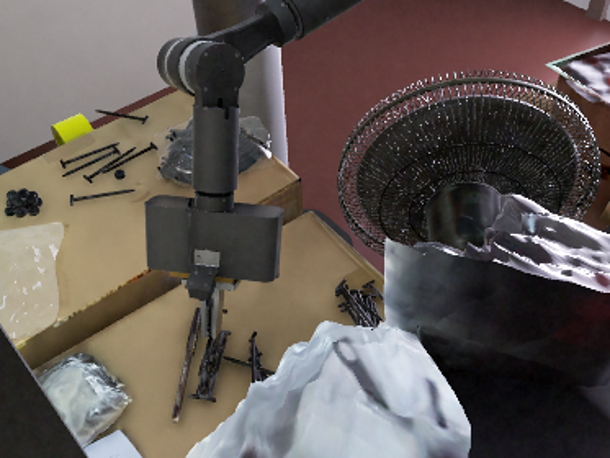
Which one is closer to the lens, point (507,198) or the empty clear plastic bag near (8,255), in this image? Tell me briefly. I'd say point (507,198).
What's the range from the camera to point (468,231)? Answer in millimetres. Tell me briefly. Maybe 1092 mm.
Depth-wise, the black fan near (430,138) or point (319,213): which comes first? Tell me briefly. The black fan near (430,138) sits closer.
